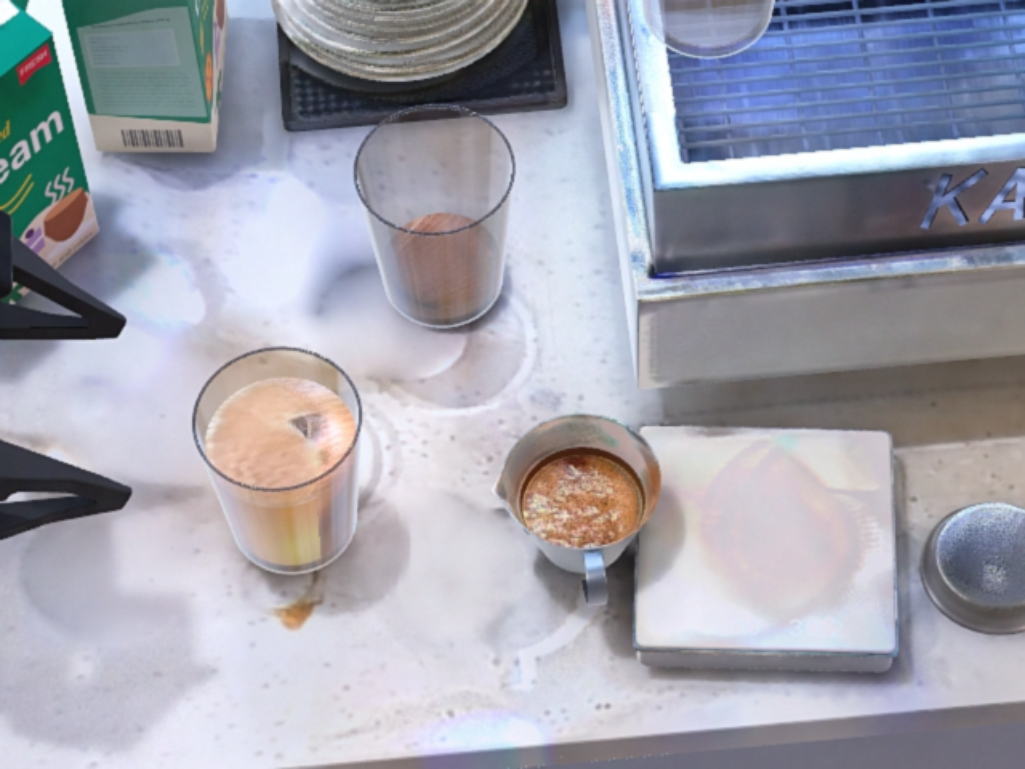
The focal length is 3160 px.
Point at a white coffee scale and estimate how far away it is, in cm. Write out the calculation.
Pixel: (718, 564)
Edges: (635, 545), (894, 551)
Size in pixels = √((894 - 635)² + (551 - 545)²) = 259 px
Physical size ≈ 12.0 cm
Depth = focal length · physical size / size in pixels = 3160 · 12.0 / 259 = 146.4 cm
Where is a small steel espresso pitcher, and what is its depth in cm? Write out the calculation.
Pixel: (567, 487)
Edges: (536, 543), (650, 446)
Size in pixels = √((650 - 536)² + (543 - 446)²) = 150 px
Physical size ≈ 7.3 cm
Depth = focal length · physical size / size in pixels = 3160 · 7.3 / 150 = 153.8 cm
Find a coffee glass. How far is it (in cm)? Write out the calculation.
Pixel: (300, 460)
Edges: (277, 346), (277, 571)
Size in pixels = 571 - 346 = 225 px
Physical size ≈ 11.0 cm
Depth = focal length · physical size / size in pixels = 3160 · 11.0 / 225 = 154.5 cm
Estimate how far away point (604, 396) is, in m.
1.544
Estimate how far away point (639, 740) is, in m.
1.447
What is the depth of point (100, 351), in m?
1.567
